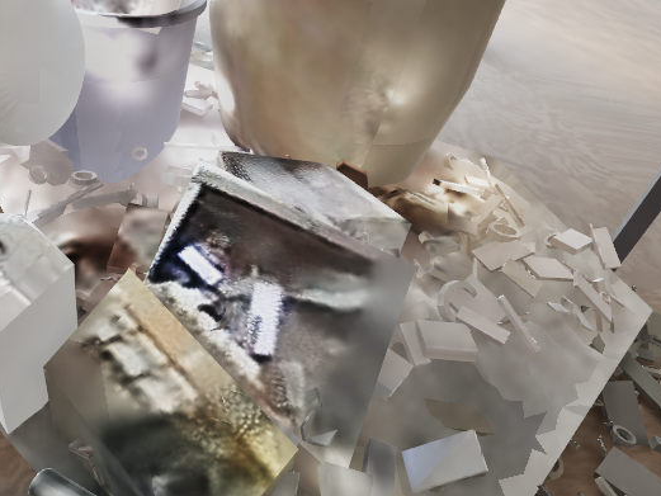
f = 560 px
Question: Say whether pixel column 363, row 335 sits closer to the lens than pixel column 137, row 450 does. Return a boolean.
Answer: False

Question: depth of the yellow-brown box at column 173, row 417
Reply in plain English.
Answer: The yellow-brown box at column 173, row 417 sits about 405 millimeters away.

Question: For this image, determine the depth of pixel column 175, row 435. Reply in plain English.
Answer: I'd say 397 millimeters.

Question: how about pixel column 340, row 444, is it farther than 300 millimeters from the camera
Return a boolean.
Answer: True

